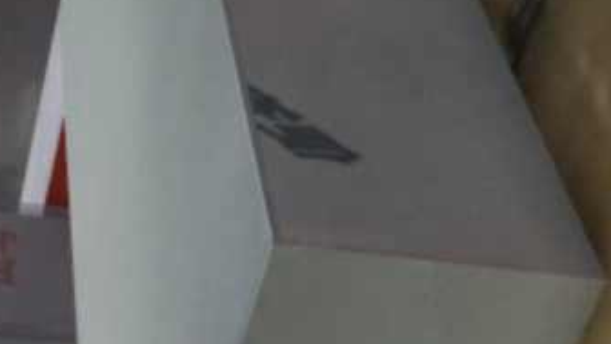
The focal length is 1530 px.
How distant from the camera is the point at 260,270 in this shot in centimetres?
26.1

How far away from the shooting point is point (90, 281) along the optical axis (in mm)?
441

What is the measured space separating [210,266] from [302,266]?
4.3 centimetres

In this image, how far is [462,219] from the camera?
0.906ft

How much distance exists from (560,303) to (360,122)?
52 millimetres

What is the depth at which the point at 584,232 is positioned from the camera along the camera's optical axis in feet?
0.930

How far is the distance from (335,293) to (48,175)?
54.1cm

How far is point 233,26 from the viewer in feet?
1.017

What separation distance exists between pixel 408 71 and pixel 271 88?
0.112 ft

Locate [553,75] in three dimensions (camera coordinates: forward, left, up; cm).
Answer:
(30.6, -5.0, 2.0)

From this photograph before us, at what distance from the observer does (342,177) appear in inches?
10.89

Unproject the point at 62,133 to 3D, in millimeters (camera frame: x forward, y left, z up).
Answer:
(758, 118, 18)

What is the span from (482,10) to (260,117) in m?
0.082

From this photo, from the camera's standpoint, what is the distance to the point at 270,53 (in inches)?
12.01

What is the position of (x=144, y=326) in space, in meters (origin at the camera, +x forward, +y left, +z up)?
(0.355, 0.037, -0.036)

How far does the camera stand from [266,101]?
29.1 cm

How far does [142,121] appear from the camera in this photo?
1.277 feet

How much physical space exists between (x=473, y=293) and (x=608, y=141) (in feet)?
0.129
